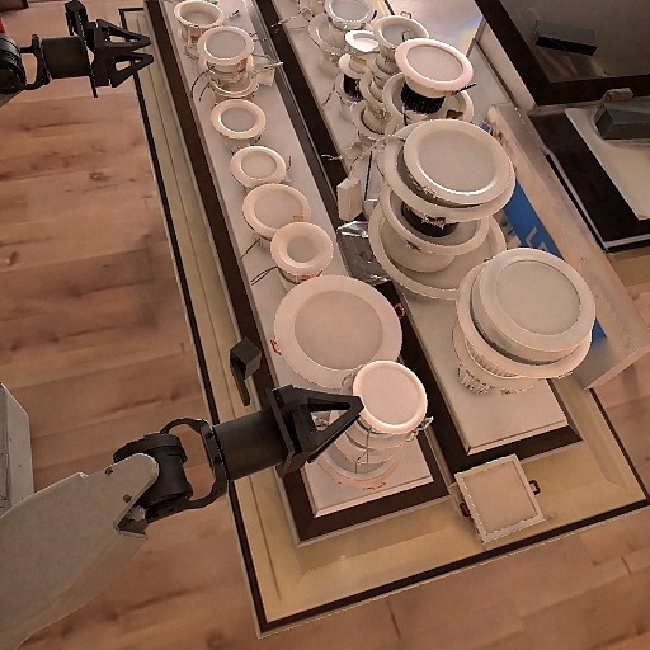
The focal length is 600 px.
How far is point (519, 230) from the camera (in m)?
1.114
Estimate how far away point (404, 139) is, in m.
0.803
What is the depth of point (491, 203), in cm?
76.7
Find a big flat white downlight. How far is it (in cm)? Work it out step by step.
Location: (330, 309)
Edge pixels: (276, 312), (399, 353)
Span in pixels = √((399 − 276)² + (353 − 312)²) = 130 px
Real span ≈ 17.3 cm
Depth = focal length × real span ÷ span in pixels = 600 × 17.3 ÷ 130 = 79.8 cm
